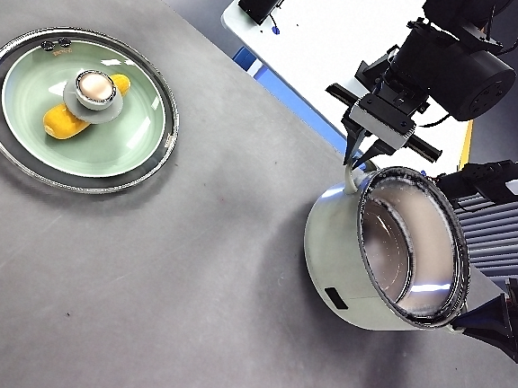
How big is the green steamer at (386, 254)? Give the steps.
Real span: about 24.0 cm
Endpoints: (383, 330), (391, 166)
Span in pixels = sqrt((391 - 383)^2 + (330 - 166)^2) = 164 px
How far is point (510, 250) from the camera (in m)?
1.658
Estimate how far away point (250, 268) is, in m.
0.525
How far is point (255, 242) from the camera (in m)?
0.542
